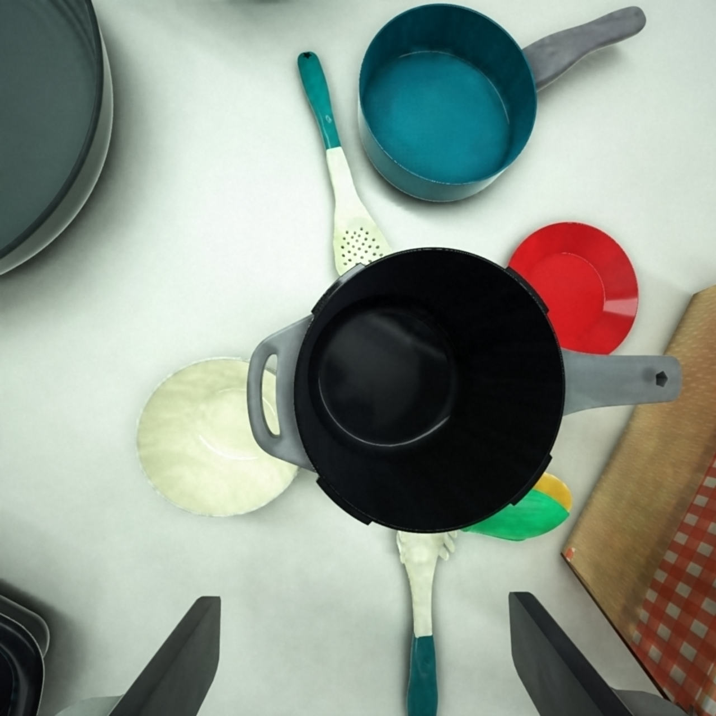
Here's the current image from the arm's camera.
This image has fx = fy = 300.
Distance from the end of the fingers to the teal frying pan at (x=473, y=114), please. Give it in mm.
287 millimetres, roughly.
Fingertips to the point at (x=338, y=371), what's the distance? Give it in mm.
117 millimetres in a straight line.
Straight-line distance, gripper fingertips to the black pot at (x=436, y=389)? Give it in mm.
129 millimetres away.
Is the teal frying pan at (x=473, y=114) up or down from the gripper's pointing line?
You'd move up.
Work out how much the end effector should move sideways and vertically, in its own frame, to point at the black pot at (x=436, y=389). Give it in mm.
Move 51 millimetres to the right and 71 millimetres up.
